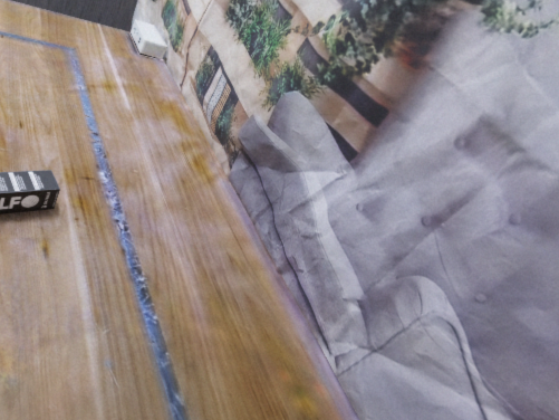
[request] which is deeper the surface at (167, 41) or the surface at (2, 191)
[reply] The surface at (167, 41).
[request] What's the distance to the surface at (362, 276) from the camera position?
[reply] 67.5 cm.
[request] Is the distance from the camera to the surface at (388, 48) smaller than the distance from the camera to the surface at (145, 217)?
[reply] Yes.
[request] Which of the surface at (38, 363) and the surface at (349, 200) is at the greater distance from the camera?
[reply] The surface at (349, 200).
